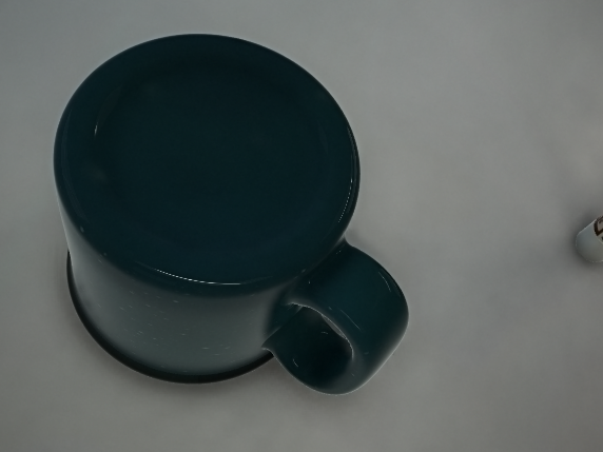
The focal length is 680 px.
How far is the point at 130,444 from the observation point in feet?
0.84

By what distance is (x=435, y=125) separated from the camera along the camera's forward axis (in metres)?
0.35

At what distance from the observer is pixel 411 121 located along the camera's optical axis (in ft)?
1.15

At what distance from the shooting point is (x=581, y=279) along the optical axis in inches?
12.88

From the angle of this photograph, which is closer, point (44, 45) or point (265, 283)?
point (265, 283)

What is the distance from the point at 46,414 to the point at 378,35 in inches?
9.90

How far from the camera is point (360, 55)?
0.36 metres

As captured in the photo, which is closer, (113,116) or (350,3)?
(113,116)

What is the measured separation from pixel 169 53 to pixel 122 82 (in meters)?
0.02

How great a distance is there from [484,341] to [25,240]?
0.660 feet

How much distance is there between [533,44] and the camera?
39.3 centimetres

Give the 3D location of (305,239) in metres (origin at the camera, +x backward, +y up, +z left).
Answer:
(-0.202, -0.004, -0.001)

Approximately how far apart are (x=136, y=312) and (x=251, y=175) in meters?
0.06

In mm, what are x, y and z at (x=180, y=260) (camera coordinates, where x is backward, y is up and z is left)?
(-191, -10, 34)

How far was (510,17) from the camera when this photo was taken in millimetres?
400

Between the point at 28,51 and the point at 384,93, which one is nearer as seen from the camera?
the point at 28,51

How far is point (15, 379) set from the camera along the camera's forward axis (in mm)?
257
